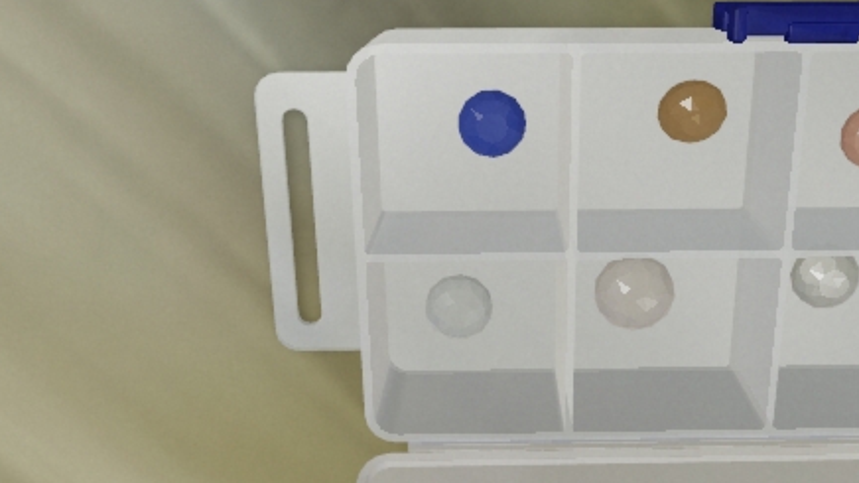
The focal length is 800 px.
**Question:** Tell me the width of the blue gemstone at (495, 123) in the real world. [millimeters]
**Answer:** 11 mm

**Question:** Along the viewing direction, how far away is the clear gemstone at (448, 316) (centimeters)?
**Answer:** 13.7 cm

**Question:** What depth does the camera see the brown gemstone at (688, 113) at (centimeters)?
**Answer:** 12.8 cm

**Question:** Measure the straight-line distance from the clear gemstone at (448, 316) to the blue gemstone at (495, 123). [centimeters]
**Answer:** 3.5 cm

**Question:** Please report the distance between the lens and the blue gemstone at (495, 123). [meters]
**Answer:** 0.128 m

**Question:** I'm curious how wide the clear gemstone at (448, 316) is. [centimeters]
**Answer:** 1.2 cm

